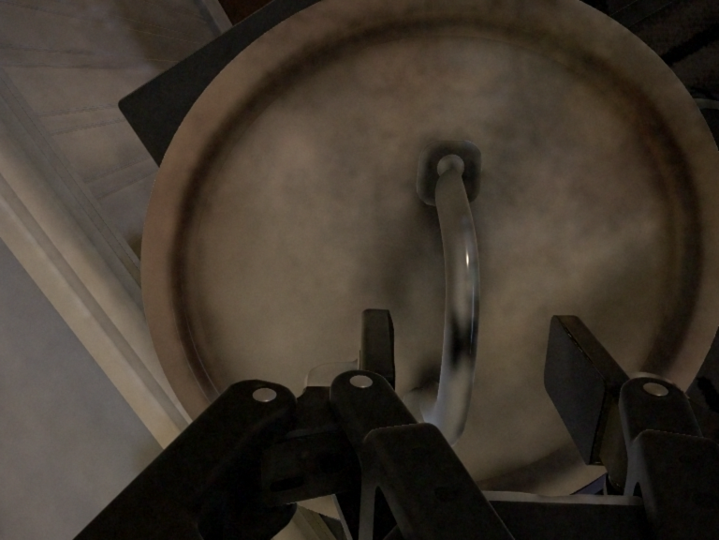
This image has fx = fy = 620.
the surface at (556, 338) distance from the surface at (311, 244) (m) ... 0.078
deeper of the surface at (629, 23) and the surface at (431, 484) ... surface at (629, 23)
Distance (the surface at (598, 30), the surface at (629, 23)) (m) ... 0.082
